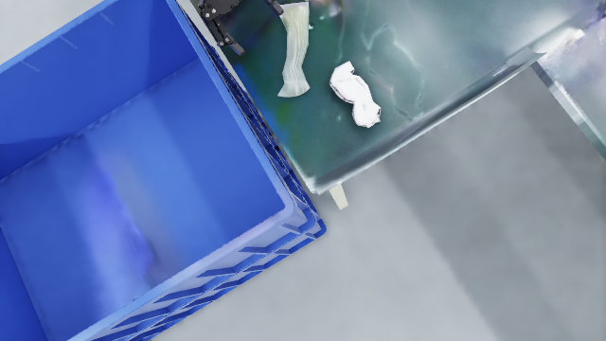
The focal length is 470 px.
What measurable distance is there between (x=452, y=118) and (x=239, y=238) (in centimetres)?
93.1

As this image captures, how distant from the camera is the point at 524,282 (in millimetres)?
1366

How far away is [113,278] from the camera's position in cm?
116.8

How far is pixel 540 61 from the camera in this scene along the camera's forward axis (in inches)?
28.54

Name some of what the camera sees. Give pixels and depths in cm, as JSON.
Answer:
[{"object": "crumpled white tissue", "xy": [346, 78], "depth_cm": 74.2}, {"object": "yellowish plastic pouch", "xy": [295, 79], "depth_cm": 76.1}, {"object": "blue plastic crate", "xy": [310, 236], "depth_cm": 129.6}]

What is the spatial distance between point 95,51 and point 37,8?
0.985 meters

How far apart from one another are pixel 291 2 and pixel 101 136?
0.703 meters

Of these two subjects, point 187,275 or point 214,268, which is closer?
point 187,275

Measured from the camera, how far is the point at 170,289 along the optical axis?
31.95 inches

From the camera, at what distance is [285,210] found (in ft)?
2.633

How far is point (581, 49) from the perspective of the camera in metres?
0.720

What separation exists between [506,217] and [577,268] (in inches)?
9.32

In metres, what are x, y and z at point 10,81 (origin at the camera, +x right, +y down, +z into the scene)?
(-0.598, -0.181, 0.963)

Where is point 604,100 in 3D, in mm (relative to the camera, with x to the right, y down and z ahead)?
(450, -104, 702)

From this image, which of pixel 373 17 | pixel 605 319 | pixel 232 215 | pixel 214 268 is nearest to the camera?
pixel 373 17

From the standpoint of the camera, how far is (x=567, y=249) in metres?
1.367

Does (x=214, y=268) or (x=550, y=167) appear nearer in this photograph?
(x=214, y=268)

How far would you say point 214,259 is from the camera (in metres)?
0.804
